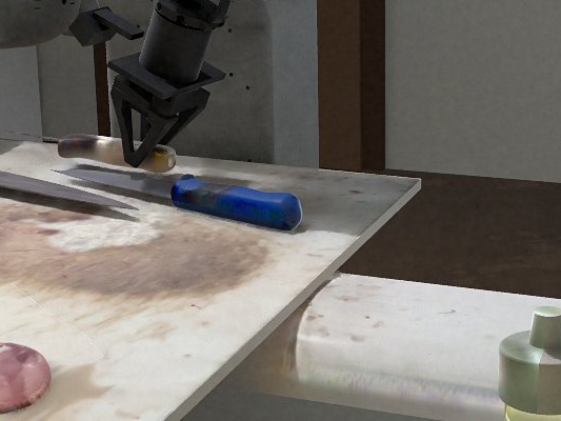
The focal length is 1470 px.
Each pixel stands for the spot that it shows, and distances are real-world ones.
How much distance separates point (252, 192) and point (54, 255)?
184 millimetres

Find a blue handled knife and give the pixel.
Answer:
(243, 200)

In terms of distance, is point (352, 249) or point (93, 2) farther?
point (93, 2)

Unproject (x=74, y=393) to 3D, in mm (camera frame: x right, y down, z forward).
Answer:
(-132, 116, 935)

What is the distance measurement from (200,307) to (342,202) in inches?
11.40

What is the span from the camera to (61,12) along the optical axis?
1635mm

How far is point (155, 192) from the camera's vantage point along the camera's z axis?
133.3cm

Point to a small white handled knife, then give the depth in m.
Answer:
(92,144), 1.420 m

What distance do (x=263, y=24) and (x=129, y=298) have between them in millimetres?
448

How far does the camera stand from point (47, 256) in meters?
1.192

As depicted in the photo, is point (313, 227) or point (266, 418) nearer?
point (266, 418)

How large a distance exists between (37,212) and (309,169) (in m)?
0.282

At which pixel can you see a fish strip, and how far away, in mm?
(11,384), 930 mm

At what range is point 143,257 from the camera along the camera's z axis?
3.901 ft

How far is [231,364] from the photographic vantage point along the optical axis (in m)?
0.992

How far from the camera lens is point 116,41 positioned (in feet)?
4.985

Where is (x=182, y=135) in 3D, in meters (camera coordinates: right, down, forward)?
(-0.102, -0.078, 1.524)

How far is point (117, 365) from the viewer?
0.978 meters

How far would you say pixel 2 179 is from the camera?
136.8 centimetres

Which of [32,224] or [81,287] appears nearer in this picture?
[81,287]
